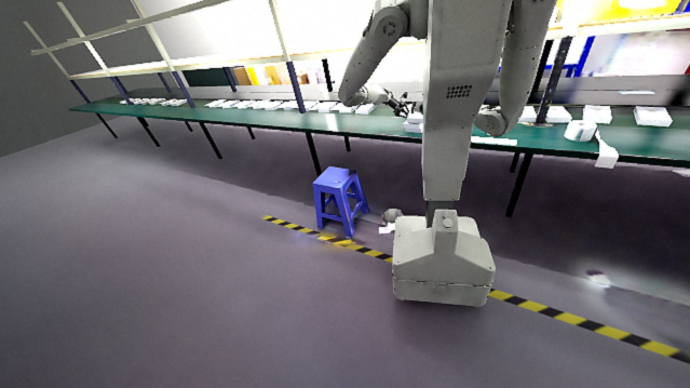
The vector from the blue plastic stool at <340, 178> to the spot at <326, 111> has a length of 0.74 m.
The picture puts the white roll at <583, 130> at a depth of 1.12 m.
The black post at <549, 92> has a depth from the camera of 1.23 m.
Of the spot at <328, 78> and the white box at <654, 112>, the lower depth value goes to the white box at <654, 112>.
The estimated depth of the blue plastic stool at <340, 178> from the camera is 1.78 m.
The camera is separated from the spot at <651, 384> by 0.96 m.
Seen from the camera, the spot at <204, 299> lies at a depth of 1.69 m.
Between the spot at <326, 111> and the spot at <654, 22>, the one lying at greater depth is the spot at <326, 111>.
